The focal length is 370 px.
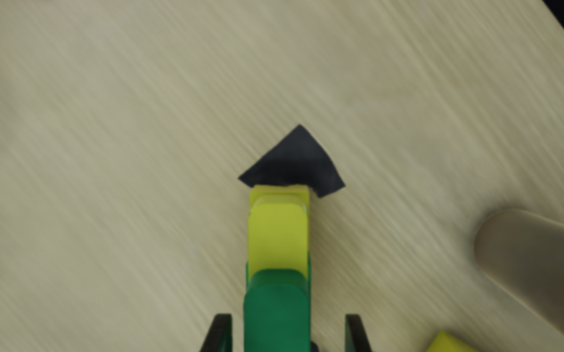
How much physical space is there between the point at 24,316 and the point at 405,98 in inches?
10.95

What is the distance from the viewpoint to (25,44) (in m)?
0.223

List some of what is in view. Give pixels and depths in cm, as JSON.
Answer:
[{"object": "yellow toy block", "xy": [278, 228], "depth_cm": 17.2}, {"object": "green toy block", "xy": [286, 312], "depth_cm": 15.8}]

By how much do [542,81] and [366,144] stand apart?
0.115 meters

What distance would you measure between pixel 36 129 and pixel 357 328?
0.217m

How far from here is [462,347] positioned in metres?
0.227

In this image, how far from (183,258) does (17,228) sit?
104 mm

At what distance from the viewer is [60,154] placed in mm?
231

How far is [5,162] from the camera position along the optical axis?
233 mm

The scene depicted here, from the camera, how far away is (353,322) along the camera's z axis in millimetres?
156

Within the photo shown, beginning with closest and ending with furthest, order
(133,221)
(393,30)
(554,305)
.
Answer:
(554,305) < (393,30) < (133,221)

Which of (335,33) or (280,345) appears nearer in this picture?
(280,345)

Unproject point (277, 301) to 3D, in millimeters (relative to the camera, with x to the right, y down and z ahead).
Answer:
(-2, 53, 157)

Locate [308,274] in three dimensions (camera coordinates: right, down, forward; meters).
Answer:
(0.013, 0.047, 0.176)

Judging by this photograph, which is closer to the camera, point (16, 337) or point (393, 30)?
point (393, 30)

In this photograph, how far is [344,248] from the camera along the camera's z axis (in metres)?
0.233

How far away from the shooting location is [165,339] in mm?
245

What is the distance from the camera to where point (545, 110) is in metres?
0.217
